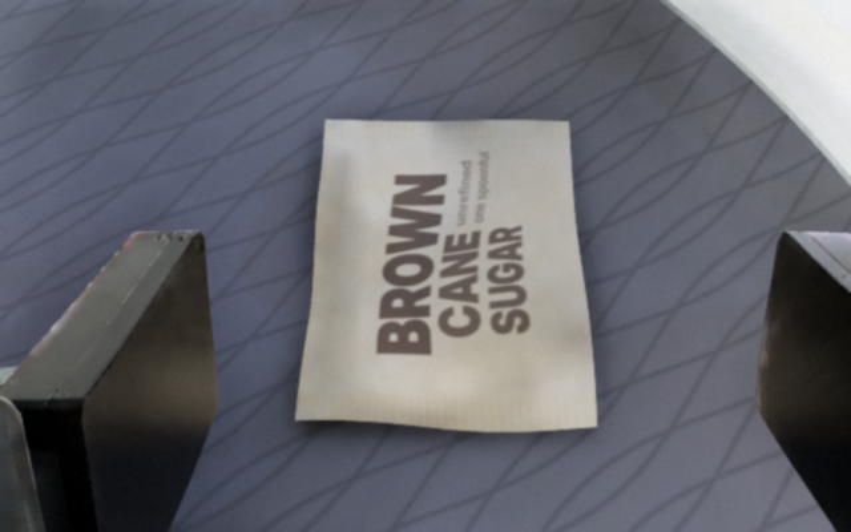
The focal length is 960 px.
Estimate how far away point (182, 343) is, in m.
0.093
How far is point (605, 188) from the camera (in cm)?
18.2
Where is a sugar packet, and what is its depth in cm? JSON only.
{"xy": [451, 266], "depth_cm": 17.1}
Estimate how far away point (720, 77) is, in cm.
19.4
